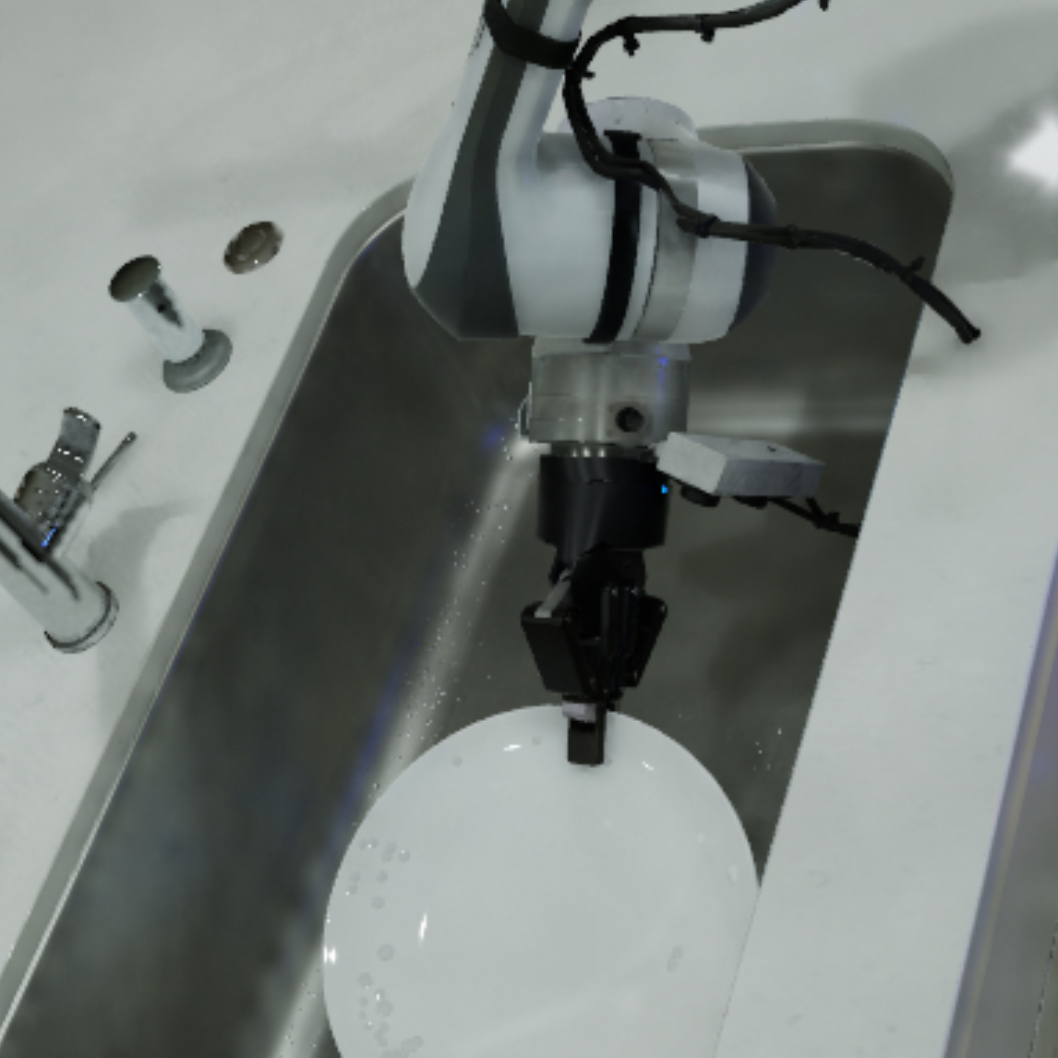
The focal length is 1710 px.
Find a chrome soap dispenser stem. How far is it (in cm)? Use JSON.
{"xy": [142, 292], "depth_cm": 106.4}
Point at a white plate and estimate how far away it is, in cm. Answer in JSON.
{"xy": [549, 884], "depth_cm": 99.0}
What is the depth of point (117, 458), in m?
1.117
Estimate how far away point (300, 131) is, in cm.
122.1
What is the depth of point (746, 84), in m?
1.045
